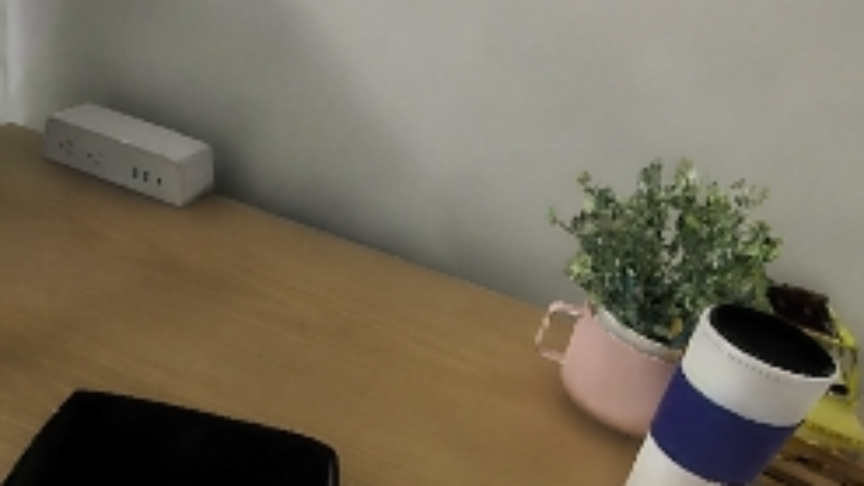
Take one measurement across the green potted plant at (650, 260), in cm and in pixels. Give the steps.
Real size ≈ 16.3 cm
Opposite edges: (581, 285), (762, 220)
Size in the image = √((762 - 581)² + (285 - 220)²) = 192 px
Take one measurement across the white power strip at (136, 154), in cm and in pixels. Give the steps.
Real size ≈ 19.9 cm
Opposite edges: (45, 121), (213, 182)
Size in the image = √((213 - 45)² + (182 - 121)²) = 179 px
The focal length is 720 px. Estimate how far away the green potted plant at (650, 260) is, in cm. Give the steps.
Depth = focal length · real size / size in the image = 720 · 16.3 / 192 = 61.1 cm
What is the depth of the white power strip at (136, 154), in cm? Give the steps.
Depth = focal length · real size / size in the image = 720 · 19.9 / 179 = 80.0 cm
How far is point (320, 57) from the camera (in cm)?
80.8
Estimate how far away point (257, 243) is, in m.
0.79
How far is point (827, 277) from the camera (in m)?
0.75
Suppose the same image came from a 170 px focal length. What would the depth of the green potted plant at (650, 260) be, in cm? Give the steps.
Depth = focal length · real size / size in the image = 170 · 16.3 / 192 = 14.4 cm
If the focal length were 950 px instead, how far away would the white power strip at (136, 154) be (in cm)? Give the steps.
Depth = focal length · real size / size in the image = 950 · 19.9 / 179 = 105.6 cm
